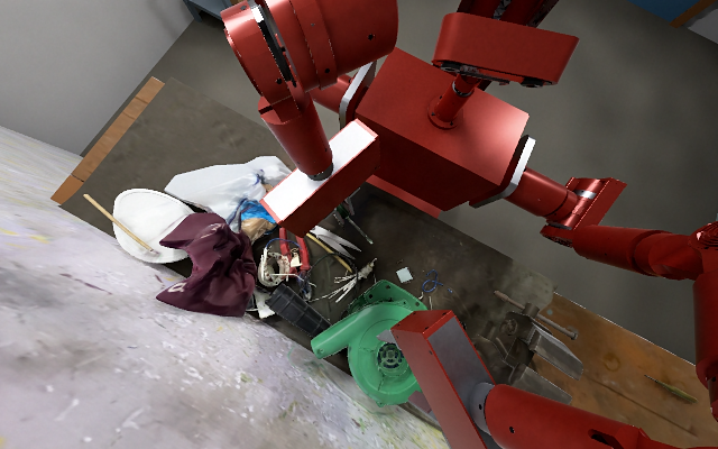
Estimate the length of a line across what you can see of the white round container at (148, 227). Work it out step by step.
Physical span ~ 16.4 cm
Edge pixels: (147, 261), (156, 191)
Span in pixels = sqrt((156 - 147)**2 + (261 - 191)**2) = 71 px
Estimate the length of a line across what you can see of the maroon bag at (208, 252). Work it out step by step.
Physical span ~ 21.5 cm
Edge pixels: (204, 311), (212, 212)
Span in pixels = sqrt((212 - 204)**2 + (311 - 212)**2) = 99 px
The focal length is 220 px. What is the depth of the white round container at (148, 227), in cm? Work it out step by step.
Distance = focal length * physical span / span in pixels = 220 * 16.4 / 71 = 50.8 cm
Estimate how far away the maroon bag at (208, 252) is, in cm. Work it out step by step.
Distance = focal length * physical span / span in pixels = 220 * 21.5 / 99 = 47.8 cm
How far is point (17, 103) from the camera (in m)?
1.03
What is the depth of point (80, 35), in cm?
110.2
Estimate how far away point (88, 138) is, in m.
1.32
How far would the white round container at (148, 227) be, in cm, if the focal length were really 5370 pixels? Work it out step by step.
Distance = focal length * physical span / span in pixels = 5370 * 16.4 / 71 = 1240.4 cm
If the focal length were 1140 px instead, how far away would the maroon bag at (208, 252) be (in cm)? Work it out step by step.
Distance = focal length * physical span / span in pixels = 1140 * 21.5 / 99 = 247.6 cm
